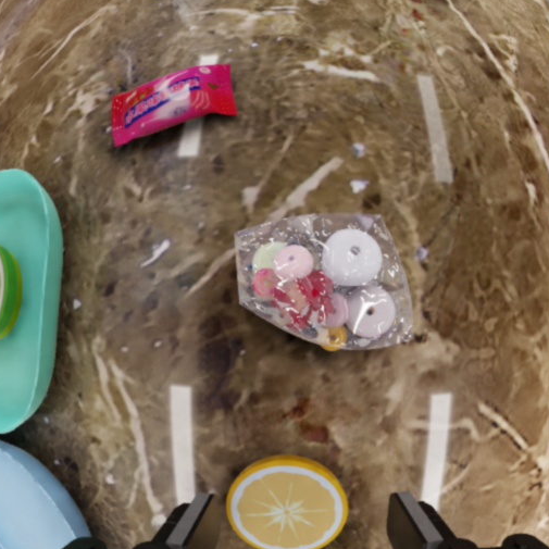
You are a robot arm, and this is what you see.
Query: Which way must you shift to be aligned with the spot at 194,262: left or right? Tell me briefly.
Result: It's left for the spot at 194,262.
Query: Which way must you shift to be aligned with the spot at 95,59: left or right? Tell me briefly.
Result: It's left for the spot at 95,59.
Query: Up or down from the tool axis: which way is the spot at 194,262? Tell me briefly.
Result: It's up in the gripper's frame.
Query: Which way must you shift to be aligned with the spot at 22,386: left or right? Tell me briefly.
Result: It's left for the spot at 22,386.
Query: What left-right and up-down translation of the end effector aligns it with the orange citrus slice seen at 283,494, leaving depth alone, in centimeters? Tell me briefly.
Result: Shift it 0.8 centimeters to the left and 0.7 centimeters up.
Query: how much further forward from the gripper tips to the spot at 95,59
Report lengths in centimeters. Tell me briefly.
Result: Approx. 1.4 centimeters.
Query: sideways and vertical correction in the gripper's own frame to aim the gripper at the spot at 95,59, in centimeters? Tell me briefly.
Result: You'd move 13.4 centimeters to the left and 23.9 centimeters up.
